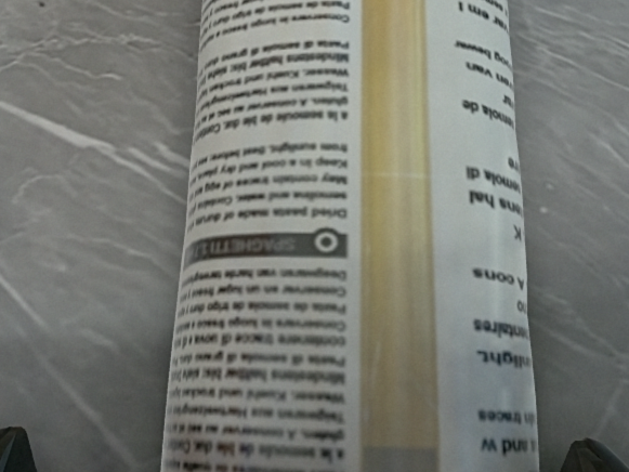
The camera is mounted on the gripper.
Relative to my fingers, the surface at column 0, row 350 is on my left.
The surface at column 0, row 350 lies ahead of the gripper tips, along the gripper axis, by 0.028 metres.
